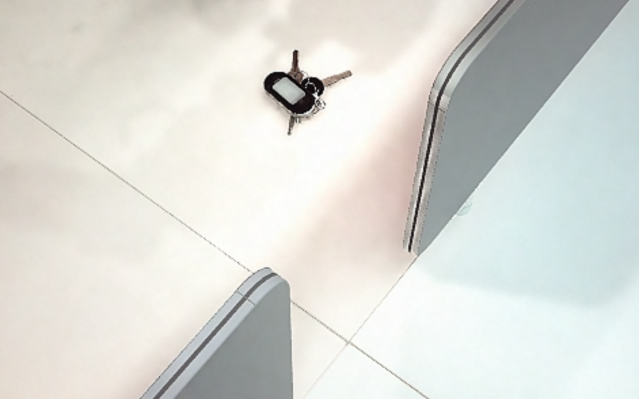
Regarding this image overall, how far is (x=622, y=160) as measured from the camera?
1.209 metres

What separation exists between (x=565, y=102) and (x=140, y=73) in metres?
0.490

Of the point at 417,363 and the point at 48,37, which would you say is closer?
the point at 417,363

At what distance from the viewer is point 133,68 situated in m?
1.265

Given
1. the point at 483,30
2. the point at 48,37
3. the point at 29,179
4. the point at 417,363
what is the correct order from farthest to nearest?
the point at 48,37, the point at 29,179, the point at 417,363, the point at 483,30

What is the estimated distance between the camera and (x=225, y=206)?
1174mm

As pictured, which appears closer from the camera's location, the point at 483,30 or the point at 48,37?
the point at 483,30

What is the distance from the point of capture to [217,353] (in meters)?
0.737

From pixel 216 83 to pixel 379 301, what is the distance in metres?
0.328

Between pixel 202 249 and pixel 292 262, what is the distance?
96mm

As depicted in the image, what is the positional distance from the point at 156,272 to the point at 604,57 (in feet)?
1.893

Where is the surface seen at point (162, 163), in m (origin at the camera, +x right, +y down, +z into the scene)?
(-0.174, -0.040, 1.201)

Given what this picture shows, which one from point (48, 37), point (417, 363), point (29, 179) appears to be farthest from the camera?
point (48, 37)

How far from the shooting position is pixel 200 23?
1.298 m

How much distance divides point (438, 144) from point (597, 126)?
38.3cm

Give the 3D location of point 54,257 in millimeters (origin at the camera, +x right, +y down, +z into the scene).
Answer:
(-278, 61, 1142)

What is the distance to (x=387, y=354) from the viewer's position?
1.092 meters

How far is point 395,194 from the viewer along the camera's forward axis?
1184mm

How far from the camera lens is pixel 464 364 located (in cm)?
108.8

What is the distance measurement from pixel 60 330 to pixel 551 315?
0.499 metres

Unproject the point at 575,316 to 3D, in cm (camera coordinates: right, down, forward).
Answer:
(26.1, 12.0, 111.5)

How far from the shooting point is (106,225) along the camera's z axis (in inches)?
45.72

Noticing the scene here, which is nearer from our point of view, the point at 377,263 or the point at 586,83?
the point at 377,263
